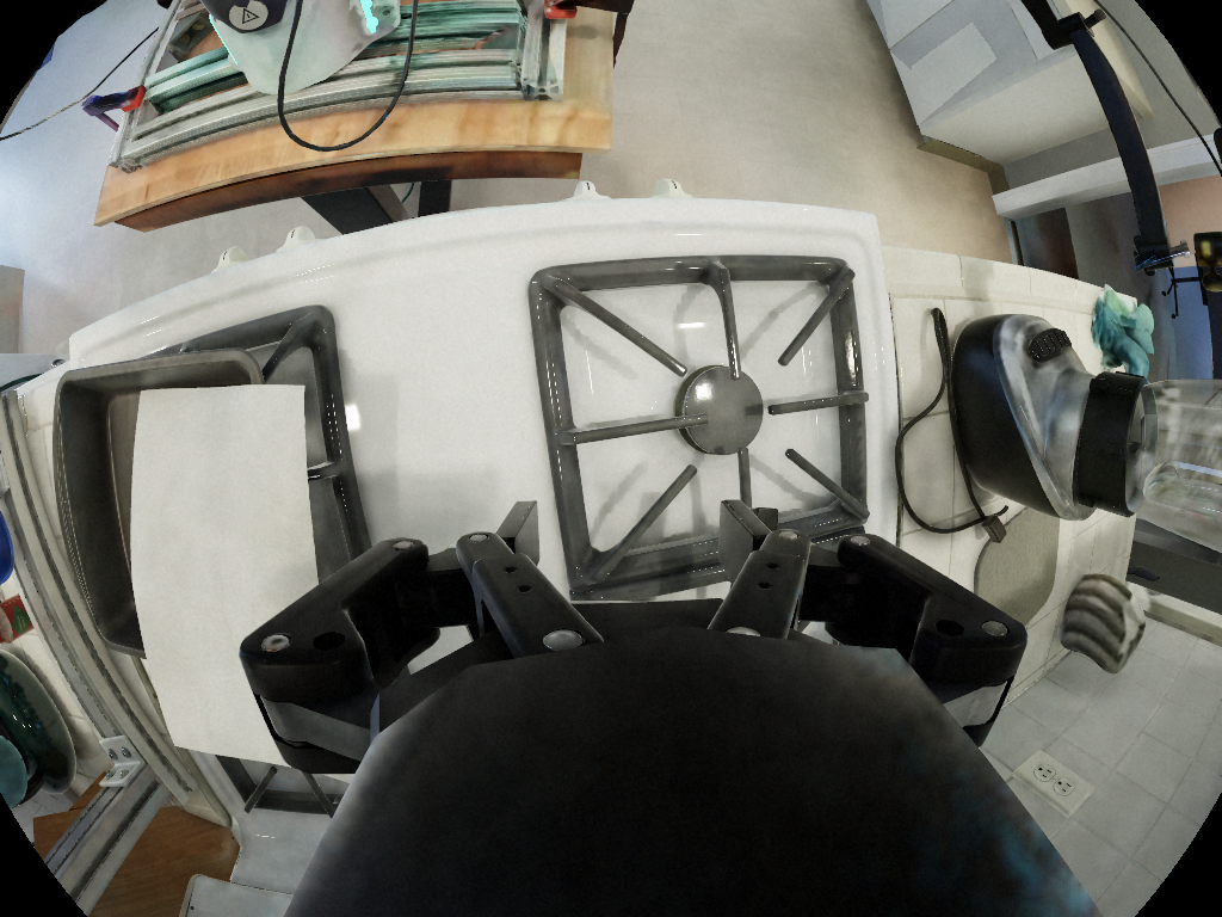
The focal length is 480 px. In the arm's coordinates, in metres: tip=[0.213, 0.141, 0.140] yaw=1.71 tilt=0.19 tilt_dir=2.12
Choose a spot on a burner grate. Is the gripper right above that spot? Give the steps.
Burner grate: at (545, 288)
Going straight down, the gripper lands at: (576, 460)
Error right in the image ≈ -0.022 m
Error up in the image ≈ 0.117 m
Image right, in the arm's axes = (cos(yaw), sin(yaw)) = (cos(1.71), sin(1.71)) = (-0.139, 0.990)
Image up, in the arm's axes = (-sin(yaw), cos(yaw)) = (-0.990, -0.139)
Move = error right × image right + error up × image up = -0.022 × (-0.139, 0.990) + 0.117 × (-0.990, -0.139) = (-0.113, -0.038) m
Target = tip + move = (0.213, 0.141) + (-0.113, -0.038) = (0.100, 0.103) m
Length of the move = √((-0.113)² + (-0.038)²) = 0.119 m
Lined up (within 0.02 m)? 0.119 ≥ 0.02, so no
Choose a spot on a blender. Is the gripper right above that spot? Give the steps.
Blender: at (1022, 454)
Going straight down, the gripper lands at: (576, 460)
Error right in the image ≈ 0.377 m
Error up in the image ≈ 0.006 m
Image right, in the arm's axes = (cos(yaw), sin(yaw)) = (cos(1.71), sin(1.71)) = (-0.139, 0.990)
Image up, in the arm's axes = (-sin(yaw), cos(yaw)) = (-0.990, -0.139)
Move = error right × image right + error up × image up = 0.377 × (-0.139, 0.990) + 0.006 × (-0.990, -0.139) = (-0.058, 0.372) m
Target = tip + move = (0.213, 0.141) + (-0.058, 0.372) = (0.155, 0.513) m
Length of the move = √((-0.058)² + 0.372²) = 0.376 m
Lined up (within 0.02 m)? 0.376 ≥ 0.02, so no
